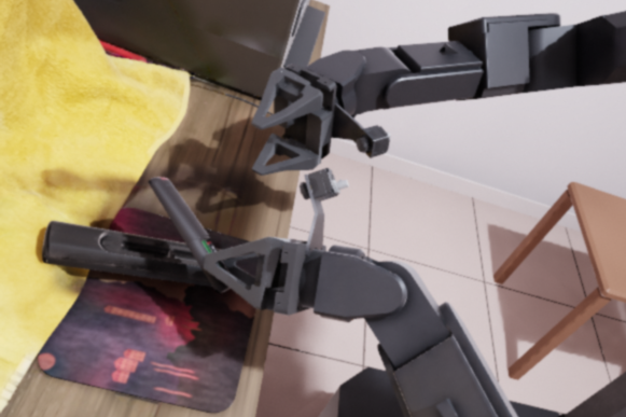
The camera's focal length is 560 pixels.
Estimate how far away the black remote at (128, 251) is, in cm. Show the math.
Real size: about 4.4 cm
Opposite edges: (125, 274), (131, 234)
Apparent size = sqrt((131 - 125)^2 + (274 - 234)^2) = 40 px
Depth = focal length * real size / apparent size = 560 * 4.4 / 40 = 61.6 cm
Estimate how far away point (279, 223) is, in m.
0.748
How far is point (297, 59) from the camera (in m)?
0.950
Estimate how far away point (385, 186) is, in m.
2.086
